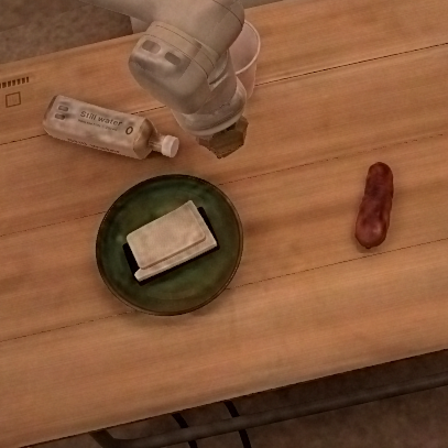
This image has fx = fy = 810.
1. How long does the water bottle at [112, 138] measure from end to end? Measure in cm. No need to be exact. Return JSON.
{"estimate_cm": 19}
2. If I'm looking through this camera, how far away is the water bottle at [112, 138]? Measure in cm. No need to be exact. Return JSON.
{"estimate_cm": 118}
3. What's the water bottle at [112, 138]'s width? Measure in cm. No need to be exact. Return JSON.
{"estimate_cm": 6}
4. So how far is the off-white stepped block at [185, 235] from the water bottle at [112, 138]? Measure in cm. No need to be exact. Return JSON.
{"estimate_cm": 20}
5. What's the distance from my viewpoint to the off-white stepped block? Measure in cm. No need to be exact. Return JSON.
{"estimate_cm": 108}
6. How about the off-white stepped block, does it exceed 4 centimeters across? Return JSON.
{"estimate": true}
